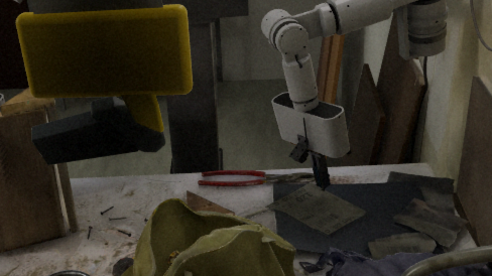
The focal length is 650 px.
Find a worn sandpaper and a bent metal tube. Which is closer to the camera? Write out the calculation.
Worn sandpaper: at (437, 228), depth ~ 119.1 cm
Bent metal tube: at (439, 265), depth ~ 88.0 cm
Compare the depths: 88.0 < 119.1
Closer: bent metal tube
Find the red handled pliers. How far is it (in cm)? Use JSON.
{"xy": [291, 176], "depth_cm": 140.6}
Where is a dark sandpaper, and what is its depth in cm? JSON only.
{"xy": [443, 188], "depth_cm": 132.2}
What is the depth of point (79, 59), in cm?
63.9
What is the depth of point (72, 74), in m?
0.648
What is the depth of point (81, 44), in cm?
63.1
